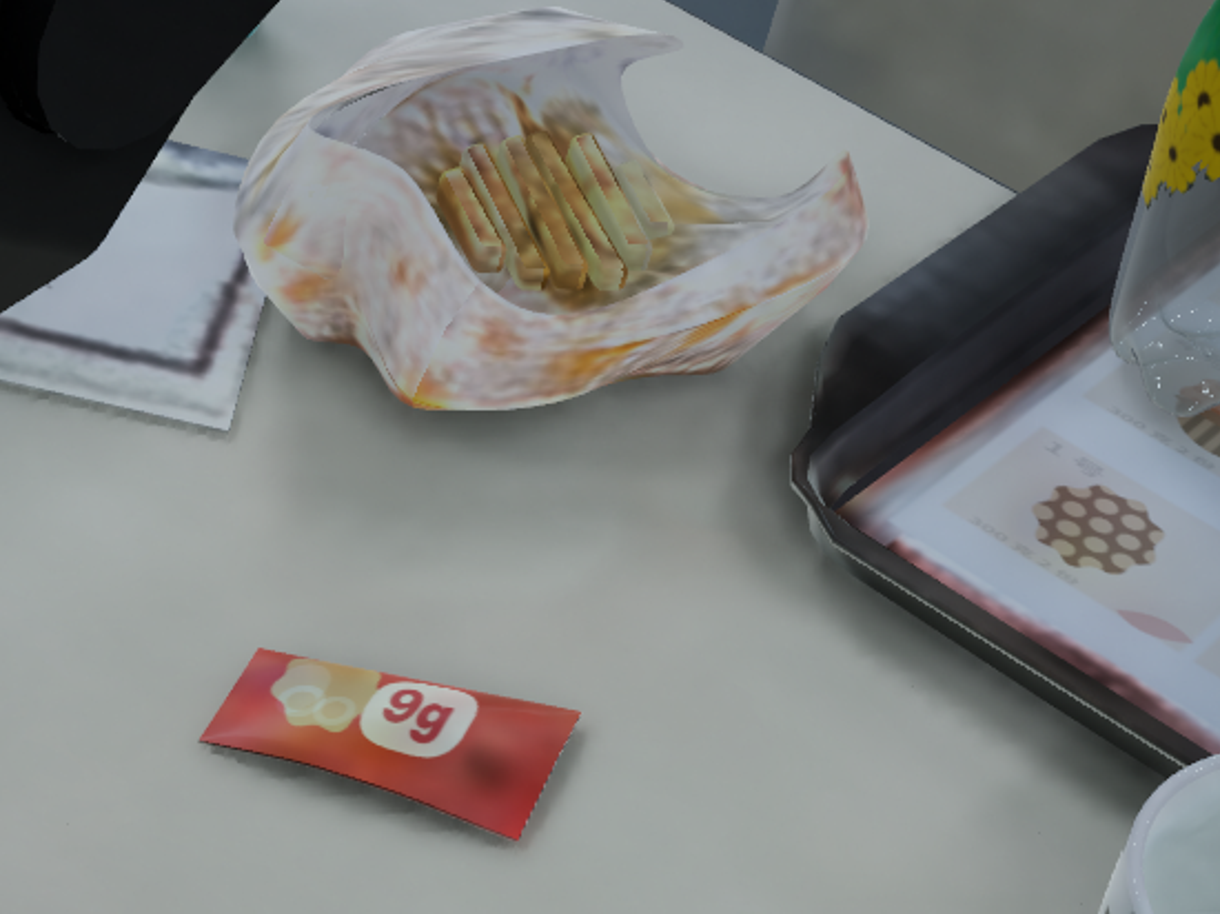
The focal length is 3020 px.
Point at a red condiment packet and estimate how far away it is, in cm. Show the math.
Location: (427, 730)
Edge pixels: (237, 679), (549, 777)
Apparent size = sqrt((549 - 237)^2 + (777 - 679)^2) = 327 px
Physical size: about 8.3 cm
Distance from the camera = focal length * physical size / apparent size = 3020 * 8.3 / 327 = 76.7 cm
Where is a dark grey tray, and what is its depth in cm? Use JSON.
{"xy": [917, 382], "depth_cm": 85.3}
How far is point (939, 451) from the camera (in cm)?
85.2
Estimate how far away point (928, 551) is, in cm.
81.8
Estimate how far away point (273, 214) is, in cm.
81.5
